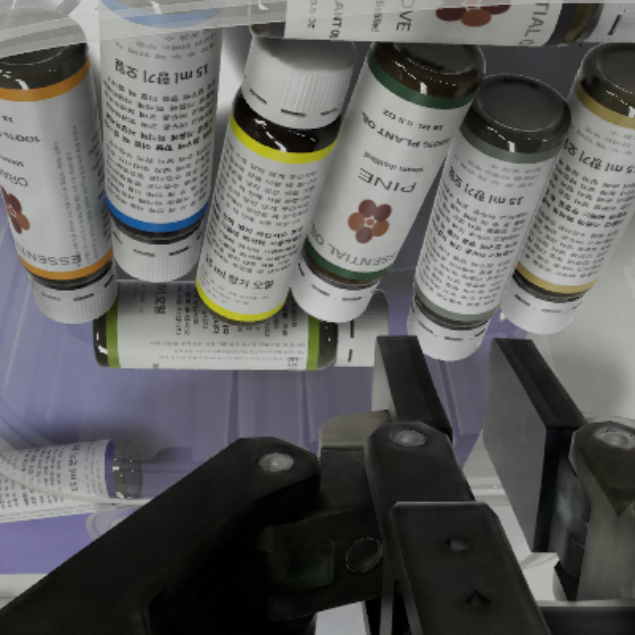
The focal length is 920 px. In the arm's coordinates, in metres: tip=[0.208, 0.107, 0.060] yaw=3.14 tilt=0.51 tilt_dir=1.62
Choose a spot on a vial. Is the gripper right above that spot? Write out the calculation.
Vial: pixel (297, 97)
Where the gripper would land: (415, 196)
Gap right in the picture ≈ -0.027 m
Gap up in the picture ≈ 0.027 m
Picture right, in the arm's axes = (cos(yaw), sin(yaw)) = (cos(3.14), sin(3.14)) = (-1.000, 0.002)
Picture up, in the arm's axes = (-sin(yaw), cos(yaw)) = (-0.002, -1.000)
Move = gap right × picture right + gap up × picture up = -0.027 × (-1.000, 0.002) + 0.027 × (-0.002, -1.000) = (0.027, -0.027) m
Goal = tip + move = (0.208, 0.107) + (0.027, -0.027) = (0.235, 0.080) m
Distance to move = √(0.027² + (-0.027)²) = 0.038 m
Lined up (within 0.02 m)? 0.038 ≥ 0.02, so no
